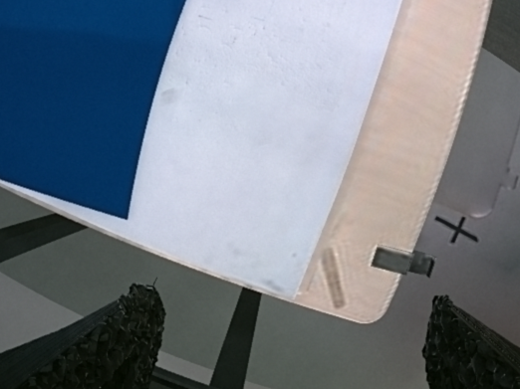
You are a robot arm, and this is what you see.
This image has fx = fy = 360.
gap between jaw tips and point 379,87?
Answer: 12 inches in a straight line.
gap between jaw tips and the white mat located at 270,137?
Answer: 10 inches in a straight line.
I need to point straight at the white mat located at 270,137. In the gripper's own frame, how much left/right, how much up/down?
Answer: Shift 1 inch left and 1 inch down.
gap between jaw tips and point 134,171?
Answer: 11 inches in a straight line.
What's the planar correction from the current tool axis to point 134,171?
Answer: Move 6 inches to the left and 2 inches down.
